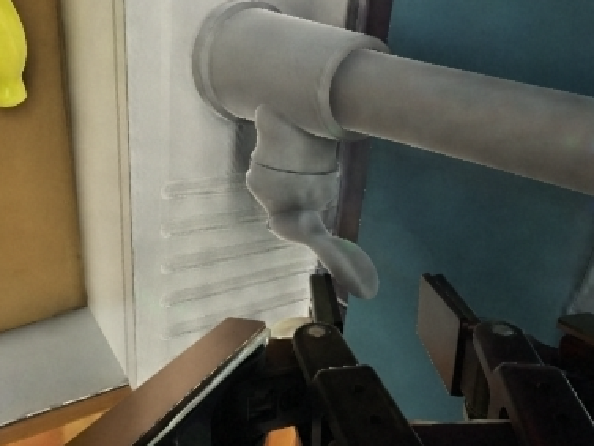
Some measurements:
nearer of the tap lever at (289,218) and the faucet at (544,131): faucet
est. distance the tap lever at (289,218) to the faucet at (544,131) (m): 0.10
nearer item, the point at (585,152) vs the point at (43,339): point at (585,152)
